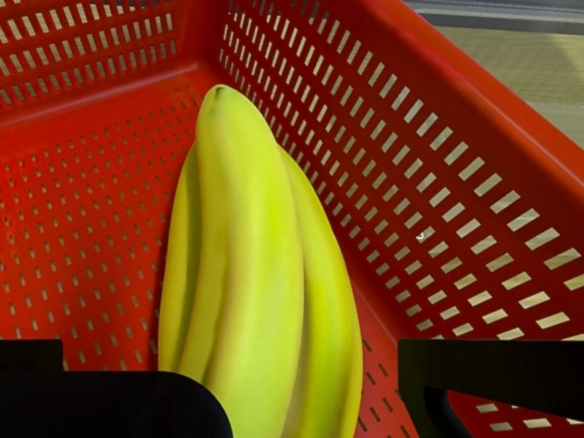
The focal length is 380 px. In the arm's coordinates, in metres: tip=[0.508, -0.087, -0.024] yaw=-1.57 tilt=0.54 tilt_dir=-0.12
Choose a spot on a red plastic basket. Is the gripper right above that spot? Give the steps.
Red plastic basket: at (560, 203)
Going straight down, the gripper lands at: (227, 372)
Offset right in the picture ≈ 0.094 m
Offset up in the picture ≈ 0.040 m
Picture right, in the arm's axes = (cos(yaw), sin(yaw)) = (cos(-1.57), sin(-1.57)) = (0.001, -1.000)
Picture up, in the arm's axes = (-sin(yaw), cos(yaw)) = (1.000, 0.001)
Move = offset right * picture right + offset up * picture up = 0.094 * (0.001, -1.000) + 0.040 * (1.000, 0.001) = (0.040, -0.094) m
New position = tip + move = (0.508, -0.087) + (0.040, -0.094) = (0.548, -0.181) m
Length of the move = sqrt(0.040^2 + (-0.094)^2) = 0.102 m
Lined up (within 0.02 m)? 0.102 >= 0.02, so no
